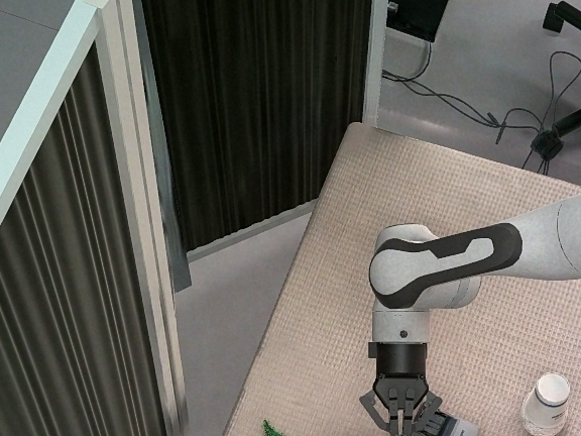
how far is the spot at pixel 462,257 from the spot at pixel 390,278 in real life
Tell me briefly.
Just about 12 centimetres.
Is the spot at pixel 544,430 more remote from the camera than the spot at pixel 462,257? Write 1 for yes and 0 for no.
1
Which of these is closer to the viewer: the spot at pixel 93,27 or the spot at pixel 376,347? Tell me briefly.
Should be the spot at pixel 93,27.
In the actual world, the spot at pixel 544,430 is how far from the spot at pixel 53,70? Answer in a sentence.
It's about 121 centimetres.
